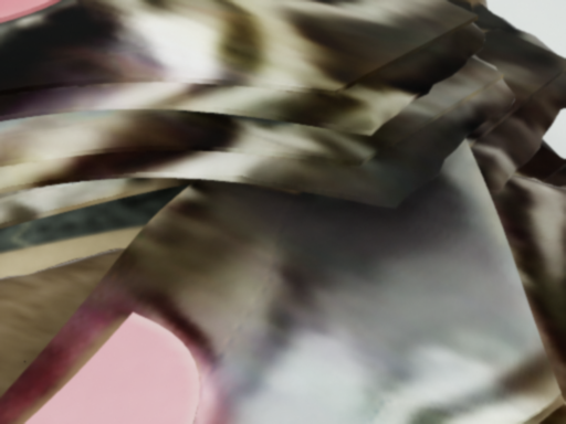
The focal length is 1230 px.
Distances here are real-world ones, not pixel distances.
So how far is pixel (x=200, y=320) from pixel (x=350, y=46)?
10.3 cm
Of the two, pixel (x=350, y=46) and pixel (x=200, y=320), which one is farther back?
Pixel (x=350, y=46)
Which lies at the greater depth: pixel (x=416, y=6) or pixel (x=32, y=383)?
Pixel (x=416, y=6)
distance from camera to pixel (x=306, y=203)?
35.4 cm
